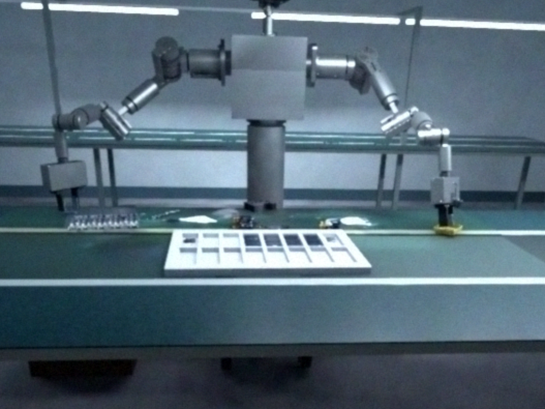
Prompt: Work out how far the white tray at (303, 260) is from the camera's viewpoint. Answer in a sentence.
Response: From the viewpoint of this photo, the white tray at (303, 260) is 1.49 metres away.

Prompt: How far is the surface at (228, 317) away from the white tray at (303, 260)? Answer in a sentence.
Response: In the real scene, the surface at (228, 317) and the white tray at (303, 260) are separated by 0.43 metres, point to point.

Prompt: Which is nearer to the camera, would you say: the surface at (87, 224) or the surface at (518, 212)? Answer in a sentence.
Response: Between the surface at (87, 224) and the surface at (518, 212), the one that comes first in depth is the surface at (87, 224).

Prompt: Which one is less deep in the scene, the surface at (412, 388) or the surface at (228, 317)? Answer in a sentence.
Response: Measured from the camera, the closer of the surface at (412, 388) and the surface at (228, 317) is the surface at (228, 317).

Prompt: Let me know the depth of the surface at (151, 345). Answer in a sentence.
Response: The z-distance from the camera to the surface at (151, 345) is 0.98 metres.

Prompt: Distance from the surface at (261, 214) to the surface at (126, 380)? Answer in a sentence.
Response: The surface at (126, 380) and the surface at (261, 214) are 0.93 metres apart.

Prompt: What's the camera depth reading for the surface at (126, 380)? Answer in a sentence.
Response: From the lens, the surface at (126, 380) is about 2.16 metres away.

